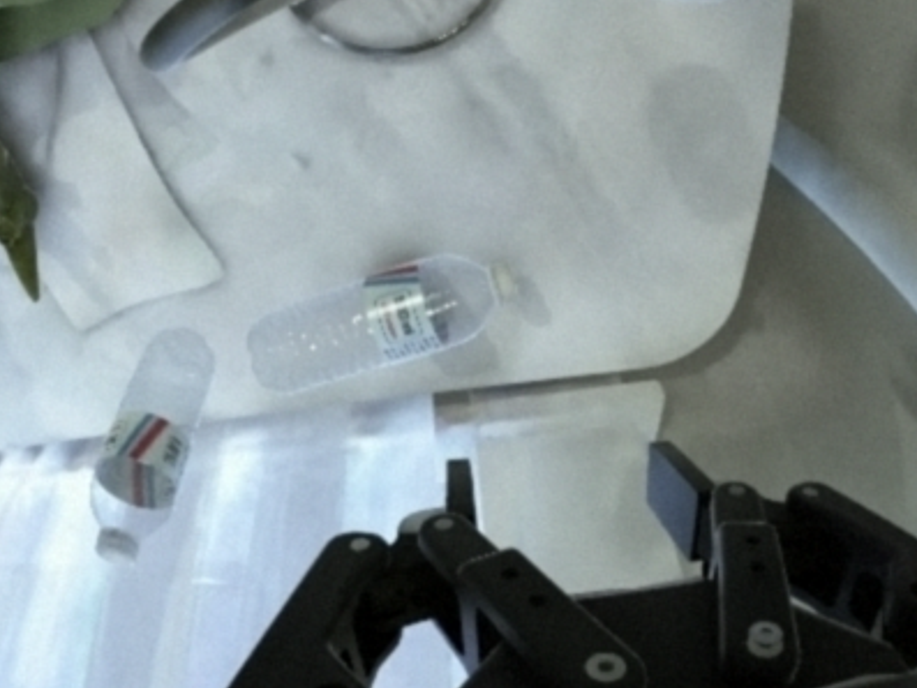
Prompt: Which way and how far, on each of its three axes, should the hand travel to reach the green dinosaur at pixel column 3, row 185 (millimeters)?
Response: 333 mm to the left / 137 mm up / 143 mm forward

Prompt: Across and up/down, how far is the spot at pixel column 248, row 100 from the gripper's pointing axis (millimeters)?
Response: 155 mm to the left / 166 mm up

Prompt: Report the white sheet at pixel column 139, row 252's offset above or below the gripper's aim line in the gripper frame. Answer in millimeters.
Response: 78 mm up

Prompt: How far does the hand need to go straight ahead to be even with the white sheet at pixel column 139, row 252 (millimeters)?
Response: 216 mm

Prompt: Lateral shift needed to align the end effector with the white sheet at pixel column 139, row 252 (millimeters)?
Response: 261 mm to the left

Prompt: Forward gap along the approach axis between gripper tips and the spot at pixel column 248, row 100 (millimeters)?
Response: 172 mm

